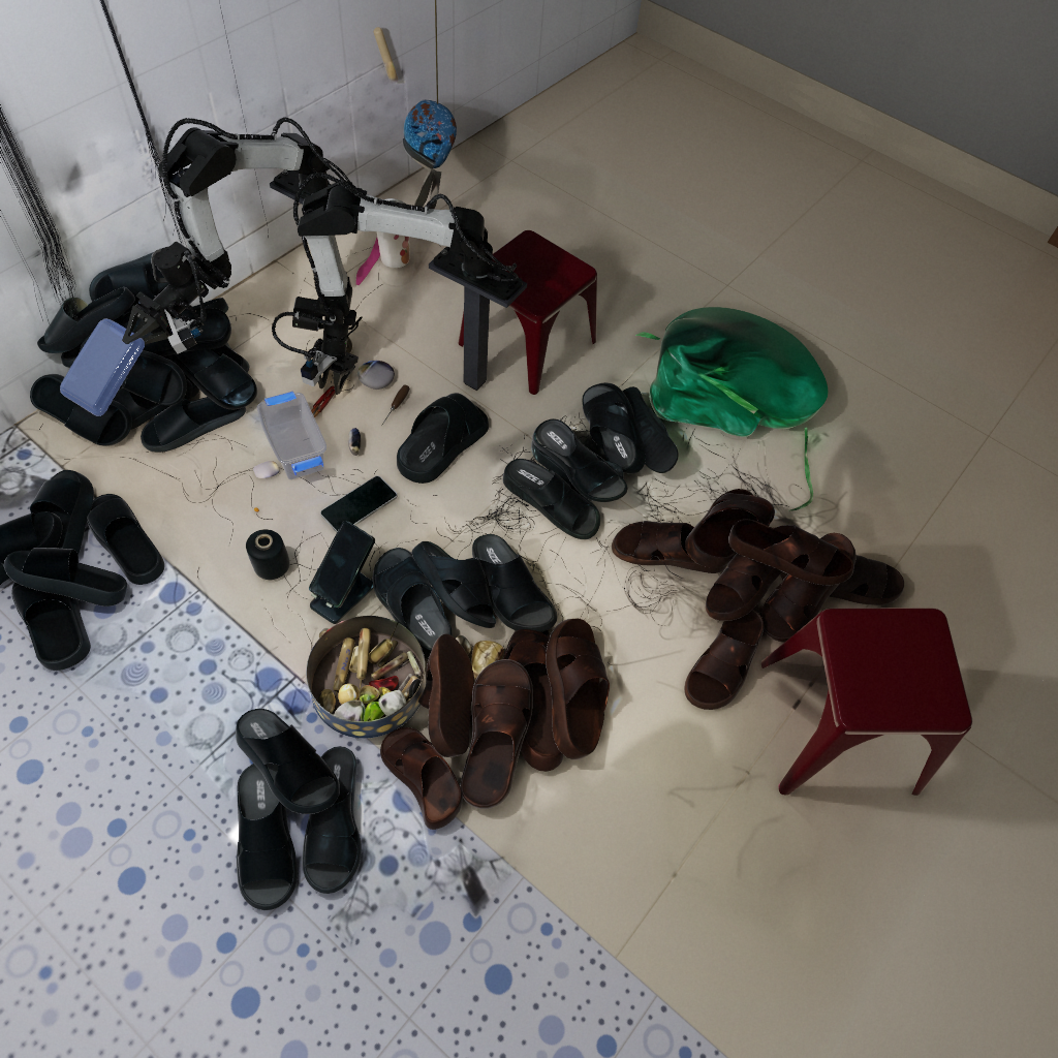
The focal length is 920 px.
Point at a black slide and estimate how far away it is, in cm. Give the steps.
Position in the image: (224, 375)
Endpoints: (200, 389), (230, 358)
Apparent size = √((230 - 200)² + (389 - 358)²) = 43 px
True size ≈ 10.6 cm
Distance from the camera = focal length · true size / apparent size = 920 · 10.6 / 43 = 226.8 cm
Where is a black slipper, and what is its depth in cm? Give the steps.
Position in the image: (263, 810)
Endpoints: (238, 836), (291, 836)
Apparent size = 291 - 238 = 53 px
True size ≈ 9.2 cm
Distance from the camera = focal length · true size / apparent size = 920 · 9.2 / 53 = 159.7 cm
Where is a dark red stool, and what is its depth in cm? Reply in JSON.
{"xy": [909, 695], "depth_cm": 161.4}
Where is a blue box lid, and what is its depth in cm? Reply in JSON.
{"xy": [96, 386], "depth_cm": 193.8}
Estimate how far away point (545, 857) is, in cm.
171.4
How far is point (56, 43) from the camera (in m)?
1.743
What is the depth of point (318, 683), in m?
1.869
